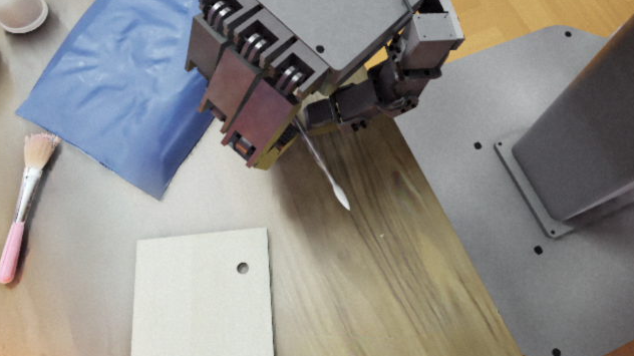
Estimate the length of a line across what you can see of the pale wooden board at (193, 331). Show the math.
True size ~ 10.4 cm
Edge pixels: (132, 331), (272, 331)
Size in the image = 272 - 132 = 140 px
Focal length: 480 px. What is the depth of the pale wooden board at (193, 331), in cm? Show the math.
Depth = focal length * true size / size in the image = 480 * 10.4 / 140 = 35.7 cm
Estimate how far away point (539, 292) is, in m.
0.711
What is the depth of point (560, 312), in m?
0.701
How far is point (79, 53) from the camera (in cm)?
45.5
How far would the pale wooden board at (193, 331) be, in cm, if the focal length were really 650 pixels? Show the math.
Depth = focal length * true size / size in the image = 650 * 10.4 / 140 = 48.3 cm
